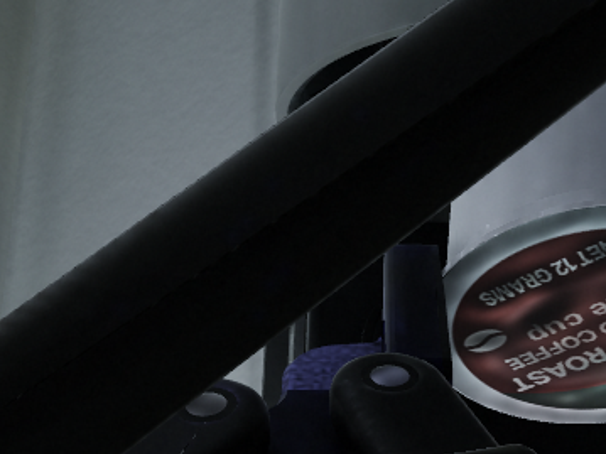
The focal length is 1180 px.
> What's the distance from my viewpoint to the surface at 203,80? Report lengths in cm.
98.4 centimeters
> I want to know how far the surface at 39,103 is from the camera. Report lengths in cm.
113.4 centimeters
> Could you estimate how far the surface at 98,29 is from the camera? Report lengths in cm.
110.0 centimeters
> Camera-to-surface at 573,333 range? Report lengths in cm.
16.2 centimeters
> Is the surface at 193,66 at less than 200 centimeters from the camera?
Yes
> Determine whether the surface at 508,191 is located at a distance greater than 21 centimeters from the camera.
No
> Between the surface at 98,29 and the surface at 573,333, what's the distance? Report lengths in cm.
98.5 centimeters
